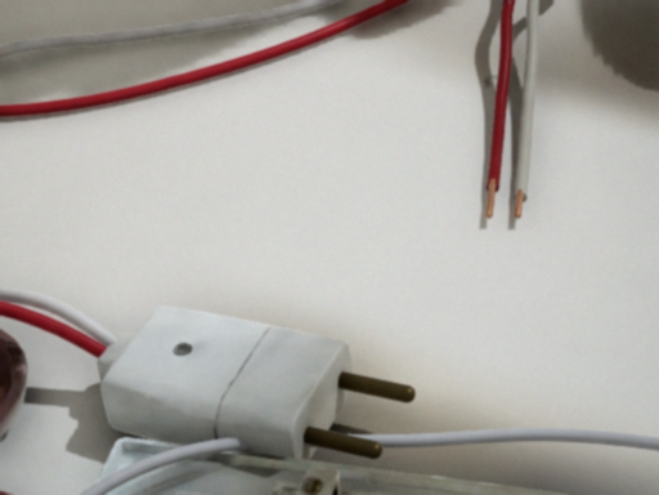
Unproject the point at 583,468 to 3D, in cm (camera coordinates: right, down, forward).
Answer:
(5.7, 4.9, 51.2)

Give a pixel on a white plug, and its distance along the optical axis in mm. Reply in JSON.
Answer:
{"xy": [245, 389], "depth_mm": 513}

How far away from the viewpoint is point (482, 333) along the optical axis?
55.0 cm

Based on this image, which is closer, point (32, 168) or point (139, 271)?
point (139, 271)

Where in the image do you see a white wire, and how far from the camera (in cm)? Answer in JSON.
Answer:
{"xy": [10, 50], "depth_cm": 65.3}

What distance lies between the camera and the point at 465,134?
0.614 meters

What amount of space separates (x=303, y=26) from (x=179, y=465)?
187mm

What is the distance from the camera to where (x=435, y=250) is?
1.890ft

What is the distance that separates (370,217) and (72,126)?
0.094 meters

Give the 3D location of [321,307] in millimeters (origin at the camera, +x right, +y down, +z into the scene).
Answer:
(-2, 15, 563)

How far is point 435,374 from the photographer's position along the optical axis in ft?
1.772

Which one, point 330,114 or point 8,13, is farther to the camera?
point 8,13

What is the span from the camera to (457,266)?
57.1cm

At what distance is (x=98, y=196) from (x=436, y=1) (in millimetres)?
124

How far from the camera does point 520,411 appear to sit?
1.732 feet

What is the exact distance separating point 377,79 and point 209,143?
0.052m

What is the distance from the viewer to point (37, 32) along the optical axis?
26.35 inches

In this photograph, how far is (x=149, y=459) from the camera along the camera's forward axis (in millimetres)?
504

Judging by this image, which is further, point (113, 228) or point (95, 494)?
point (113, 228)
